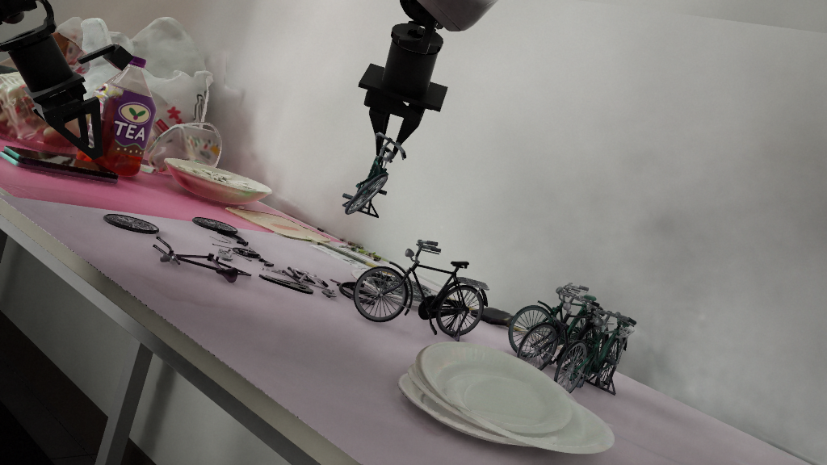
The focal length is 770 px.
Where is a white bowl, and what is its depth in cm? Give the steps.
Position in the image: (199, 186)
Opposite edges: (169, 171), (263, 197)
Size in the image = sqrt((263 - 169)**2 + (197 - 171)**2) = 98 px
Real size ~ 17.3 cm
Distance from the camera = focal length * real size / size in the image = 770 * 17.3 / 98 = 135.9 cm
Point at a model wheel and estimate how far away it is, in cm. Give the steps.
Position in the image: (122, 224)
Opposite edges: (103, 217), (158, 230)
Size in the image = sqrt((158 - 103)**2 + (230 - 217)**2) = 57 px
Real size ~ 6.9 cm
Distance from the camera = focal length * real size / size in the image = 770 * 6.9 / 57 = 93.2 cm
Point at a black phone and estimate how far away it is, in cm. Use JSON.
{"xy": [98, 169], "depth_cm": 123.3}
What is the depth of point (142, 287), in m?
0.740
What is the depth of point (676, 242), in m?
1.041
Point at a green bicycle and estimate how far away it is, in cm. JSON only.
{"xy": [560, 308], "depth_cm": 97.7}
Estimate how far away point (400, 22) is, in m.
1.414
